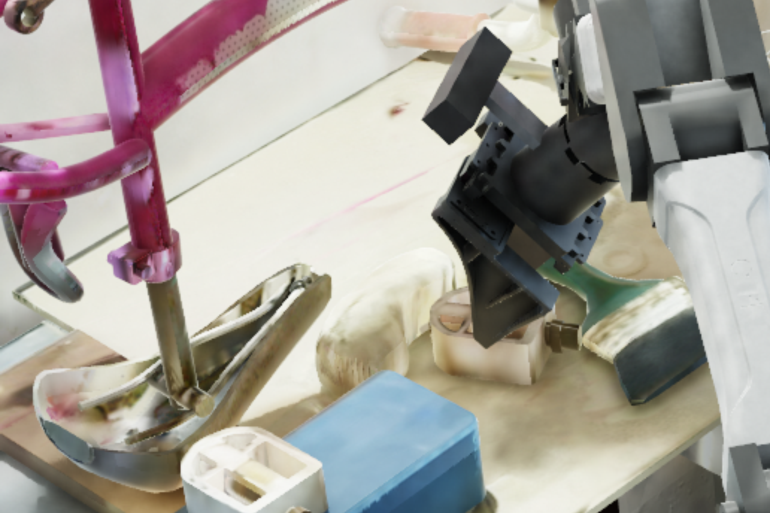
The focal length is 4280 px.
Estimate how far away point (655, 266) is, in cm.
296.5
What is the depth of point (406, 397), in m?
2.749
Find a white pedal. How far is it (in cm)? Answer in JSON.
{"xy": [239, 494], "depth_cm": 264.9}
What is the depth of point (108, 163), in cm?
262.5
